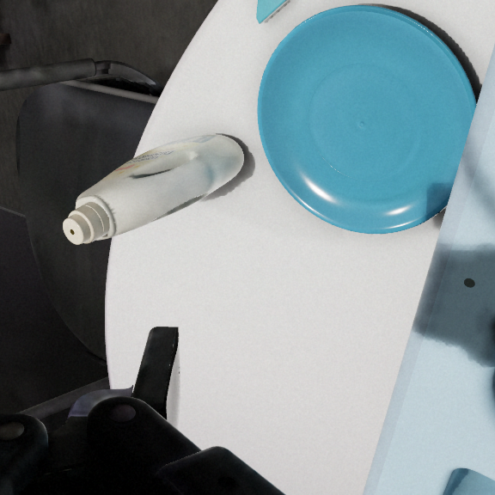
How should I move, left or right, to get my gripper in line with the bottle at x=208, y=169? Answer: left
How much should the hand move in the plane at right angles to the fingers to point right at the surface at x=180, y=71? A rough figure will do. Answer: 0.05 meters left, then 0.06 meters up
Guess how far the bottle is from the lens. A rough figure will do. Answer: 0.30 meters
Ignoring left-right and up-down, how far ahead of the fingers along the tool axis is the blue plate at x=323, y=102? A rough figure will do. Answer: 0.14 meters
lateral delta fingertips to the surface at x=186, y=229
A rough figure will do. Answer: 0.05 meters left
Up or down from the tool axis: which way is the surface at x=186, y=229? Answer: down
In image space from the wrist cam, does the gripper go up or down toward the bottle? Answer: up
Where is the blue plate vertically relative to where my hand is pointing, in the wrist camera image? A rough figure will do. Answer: 0.05 meters up
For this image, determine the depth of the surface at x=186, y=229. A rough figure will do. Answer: 0.37 meters
